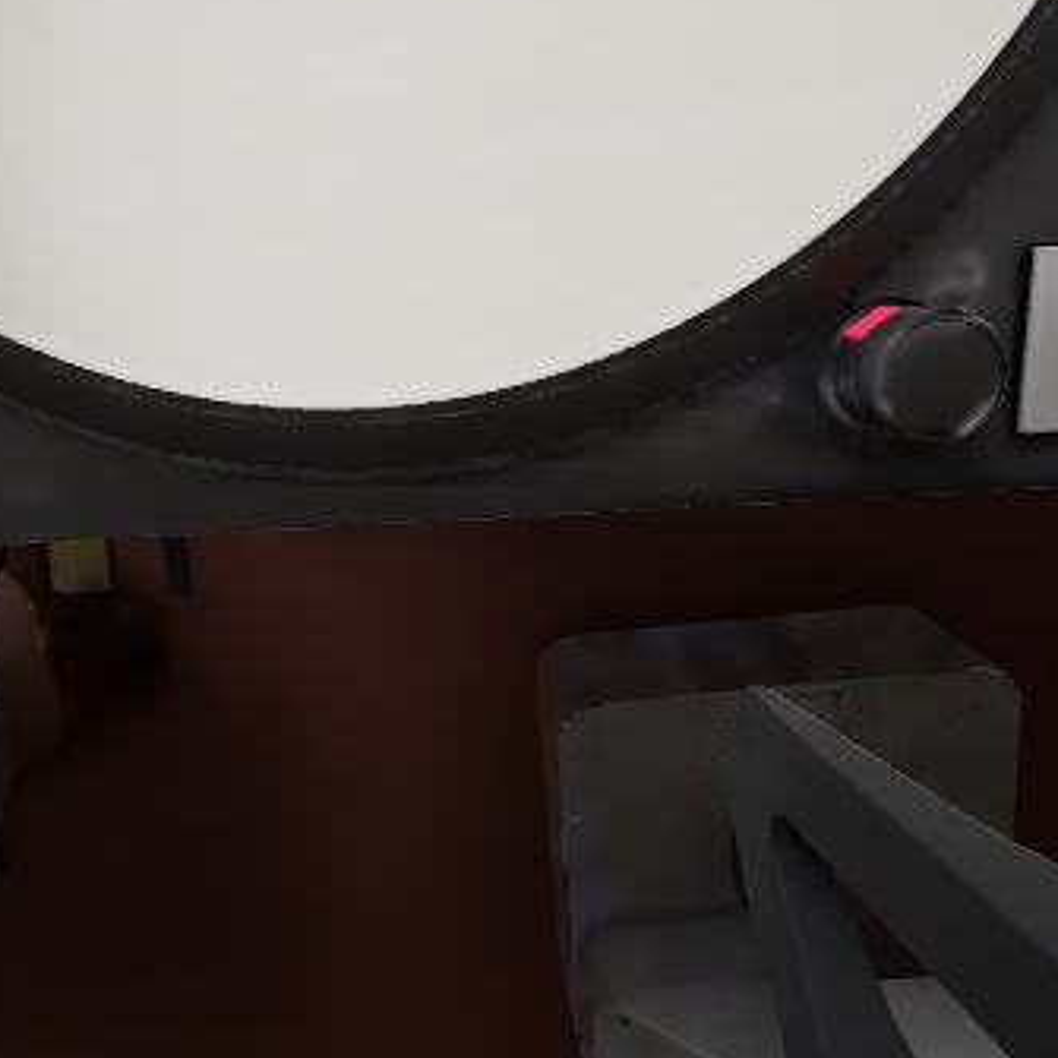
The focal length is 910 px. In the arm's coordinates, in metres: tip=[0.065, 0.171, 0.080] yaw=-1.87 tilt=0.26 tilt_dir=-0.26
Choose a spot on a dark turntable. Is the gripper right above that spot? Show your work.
Dark turntable: at (945, 364)
Going straight down, the gripper lands at: (397, 518)
Offset right in the picture ~ 0.104 m
Offset up in the picture ~ 0.040 m
Picture right, in the arm's axes = (cos(yaw), sin(yaw)) = (cos(-1.87), sin(-1.87)) = (-0.295, -0.956)
Picture up, in the arm's axes = (-sin(yaw), cos(yaw)) = (0.956, -0.295)
Move = offset right * picture right + offset up * picture up = 0.104 * (-0.295, -0.956) + 0.040 * (0.956, -0.295) = (0.008, -0.111) m
New position = tip + move = (0.065, 0.171) + (0.008, -0.111) = (0.073, 0.060) m
Distance to move = sqrt(0.008**2 + (-0.111)**2) = 0.111 m
Lined up (within 0.02 m)? 0.111 >= 0.02, so no
